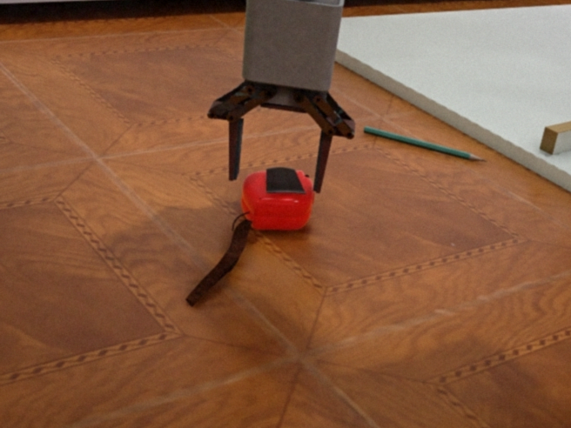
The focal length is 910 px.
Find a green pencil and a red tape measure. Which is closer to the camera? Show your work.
Green pencil: pixel (389, 135), depth ≈ 115.1 cm
Red tape measure: pixel (262, 198), depth ≈ 88.4 cm
Depths: 88.4 < 115.1
Closer to the camera: red tape measure
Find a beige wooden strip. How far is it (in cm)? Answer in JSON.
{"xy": [552, 144], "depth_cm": 112.2}
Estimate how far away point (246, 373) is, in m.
0.69
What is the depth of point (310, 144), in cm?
110.5
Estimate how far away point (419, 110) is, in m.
1.26
